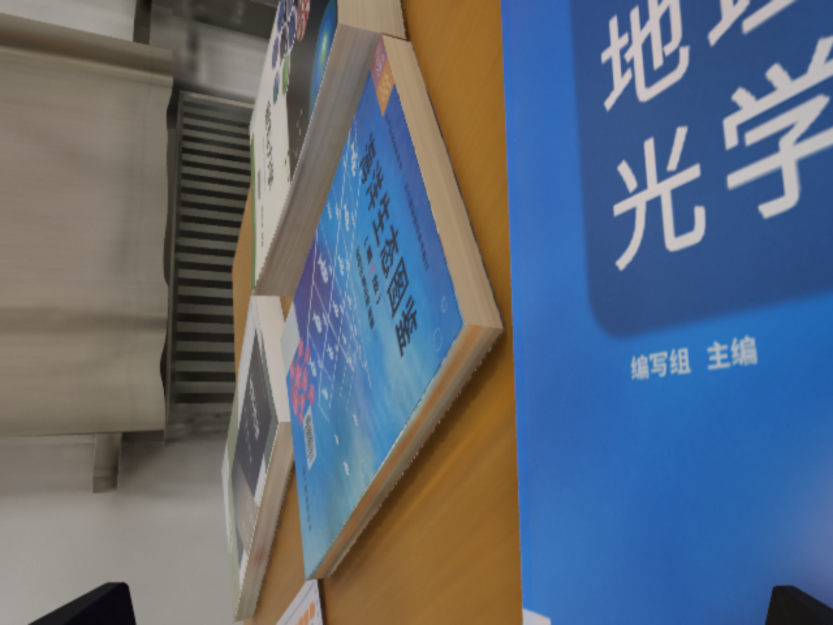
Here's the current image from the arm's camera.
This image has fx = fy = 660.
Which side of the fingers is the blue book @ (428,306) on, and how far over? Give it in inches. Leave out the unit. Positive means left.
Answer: +0.6
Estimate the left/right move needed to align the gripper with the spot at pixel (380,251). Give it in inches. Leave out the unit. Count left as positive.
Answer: +1.6
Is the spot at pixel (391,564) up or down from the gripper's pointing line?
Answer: down
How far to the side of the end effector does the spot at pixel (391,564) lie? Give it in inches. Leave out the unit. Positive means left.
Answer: +1.5
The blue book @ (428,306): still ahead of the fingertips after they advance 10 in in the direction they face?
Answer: no
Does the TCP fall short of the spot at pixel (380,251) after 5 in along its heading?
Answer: yes
